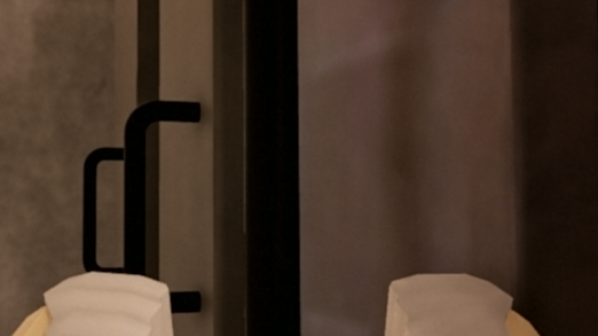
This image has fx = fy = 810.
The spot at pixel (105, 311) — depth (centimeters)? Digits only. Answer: 10.1
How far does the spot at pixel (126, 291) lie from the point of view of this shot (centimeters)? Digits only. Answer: 10.6
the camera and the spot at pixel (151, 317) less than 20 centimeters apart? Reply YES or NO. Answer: YES.
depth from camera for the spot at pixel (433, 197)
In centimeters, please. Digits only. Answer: 15.0
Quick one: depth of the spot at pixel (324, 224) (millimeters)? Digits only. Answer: 202
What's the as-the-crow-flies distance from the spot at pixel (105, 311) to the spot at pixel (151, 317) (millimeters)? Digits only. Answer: 6
